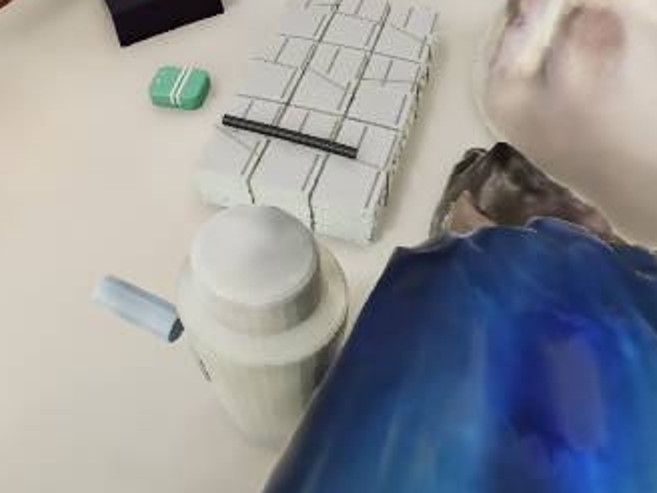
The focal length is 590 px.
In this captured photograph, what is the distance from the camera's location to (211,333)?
0.245m

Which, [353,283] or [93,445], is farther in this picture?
[353,283]

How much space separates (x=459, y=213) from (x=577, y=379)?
0.552 feet

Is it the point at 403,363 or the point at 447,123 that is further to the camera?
the point at 447,123

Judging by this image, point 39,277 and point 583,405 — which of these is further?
point 39,277

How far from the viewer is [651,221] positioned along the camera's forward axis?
1.288ft

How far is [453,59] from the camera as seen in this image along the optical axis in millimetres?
594

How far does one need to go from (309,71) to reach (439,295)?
337 mm

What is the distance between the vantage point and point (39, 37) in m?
0.626

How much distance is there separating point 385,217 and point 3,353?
1.099ft

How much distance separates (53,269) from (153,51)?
0.276 m

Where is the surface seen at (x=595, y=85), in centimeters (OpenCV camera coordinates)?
(20.1, -12.4, 40.2)

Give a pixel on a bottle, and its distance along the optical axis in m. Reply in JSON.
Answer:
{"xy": [295, 365], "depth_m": 0.248}

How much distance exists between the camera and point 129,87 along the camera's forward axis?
1.870ft

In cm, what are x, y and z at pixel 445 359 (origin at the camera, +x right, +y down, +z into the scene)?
(4.4, 4.0, 21.4)

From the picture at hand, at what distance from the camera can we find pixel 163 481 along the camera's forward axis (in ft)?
1.225

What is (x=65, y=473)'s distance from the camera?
1.219 feet

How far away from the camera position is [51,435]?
386 millimetres
